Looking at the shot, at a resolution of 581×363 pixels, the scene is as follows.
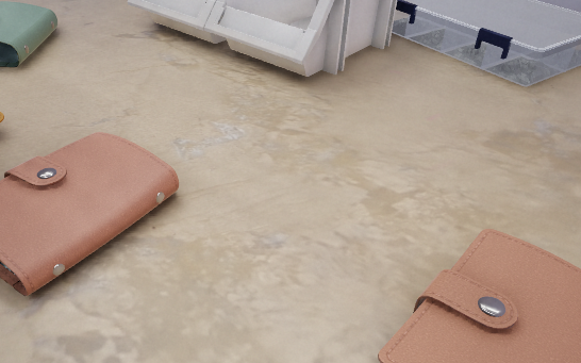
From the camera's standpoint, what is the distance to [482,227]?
298 mm

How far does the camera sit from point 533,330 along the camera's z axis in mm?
205

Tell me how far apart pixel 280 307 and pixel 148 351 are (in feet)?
0.214

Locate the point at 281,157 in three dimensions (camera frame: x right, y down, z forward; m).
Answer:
(-0.007, -0.017, 0.351)

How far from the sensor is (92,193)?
0.274 metres

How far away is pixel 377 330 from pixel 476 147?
7.70 inches

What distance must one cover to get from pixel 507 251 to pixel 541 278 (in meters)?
0.019

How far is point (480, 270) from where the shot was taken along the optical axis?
0.757 ft

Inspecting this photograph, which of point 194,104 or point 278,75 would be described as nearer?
point 194,104

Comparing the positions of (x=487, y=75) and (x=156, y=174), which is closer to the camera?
(x=156, y=174)

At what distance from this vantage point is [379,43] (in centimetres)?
52.5

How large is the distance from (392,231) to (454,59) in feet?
0.955

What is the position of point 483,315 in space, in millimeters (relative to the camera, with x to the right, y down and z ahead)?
(80, 56, 205)

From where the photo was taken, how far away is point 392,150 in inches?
14.34

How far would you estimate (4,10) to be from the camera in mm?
499

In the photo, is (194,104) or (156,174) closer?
(156,174)

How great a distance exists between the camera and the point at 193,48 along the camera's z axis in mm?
510
